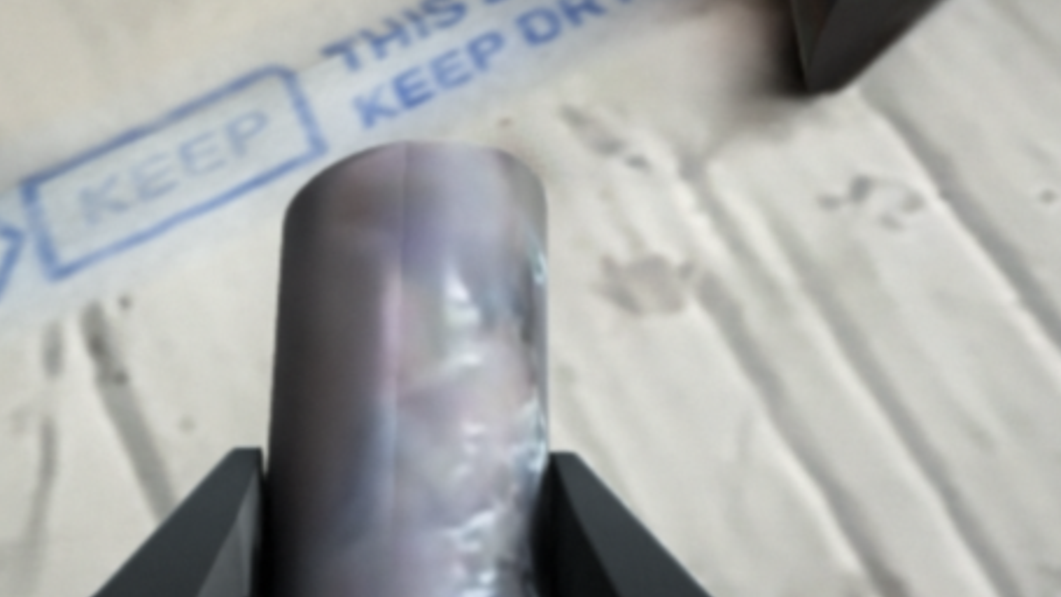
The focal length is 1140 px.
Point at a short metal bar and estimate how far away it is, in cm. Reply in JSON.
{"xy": [397, 542], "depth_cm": 9.9}
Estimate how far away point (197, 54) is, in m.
0.22
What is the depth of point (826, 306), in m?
0.20
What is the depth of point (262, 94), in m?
0.22
